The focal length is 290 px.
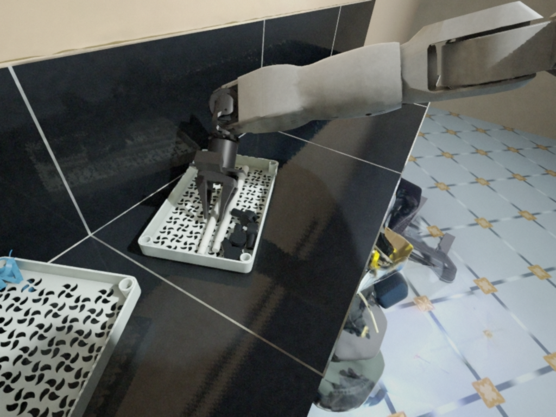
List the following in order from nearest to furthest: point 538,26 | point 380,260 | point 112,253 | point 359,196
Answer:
point 538,26, point 112,253, point 359,196, point 380,260

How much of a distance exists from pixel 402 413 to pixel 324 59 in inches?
49.73

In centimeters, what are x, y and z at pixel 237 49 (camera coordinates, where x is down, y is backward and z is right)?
(-39.3, -71.1, -10.0)

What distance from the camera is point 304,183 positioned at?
73.1 centimetres

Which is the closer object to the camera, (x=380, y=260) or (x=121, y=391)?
(x=121, y=391)

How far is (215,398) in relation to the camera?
1.198 ft

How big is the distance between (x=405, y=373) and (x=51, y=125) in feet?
4.664

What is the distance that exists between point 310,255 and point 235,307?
0.175 m

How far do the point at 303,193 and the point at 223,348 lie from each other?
400mm

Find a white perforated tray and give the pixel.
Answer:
[88,282]

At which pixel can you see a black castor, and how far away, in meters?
(237,233), 0.537 meters

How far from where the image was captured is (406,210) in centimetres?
145.5

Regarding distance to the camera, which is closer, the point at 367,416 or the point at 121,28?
the point at 121,28

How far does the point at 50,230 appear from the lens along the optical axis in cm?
47.0

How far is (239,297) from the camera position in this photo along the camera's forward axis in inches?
18.68

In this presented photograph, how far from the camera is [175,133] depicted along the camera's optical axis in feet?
2.080

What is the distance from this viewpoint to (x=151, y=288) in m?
0.471

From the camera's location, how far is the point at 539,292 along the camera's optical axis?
159.8 centimetres

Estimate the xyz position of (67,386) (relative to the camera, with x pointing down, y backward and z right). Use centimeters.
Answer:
(20.5, -33.3, -24.3)

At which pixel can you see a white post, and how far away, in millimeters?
[208, 228], 549 millimeters
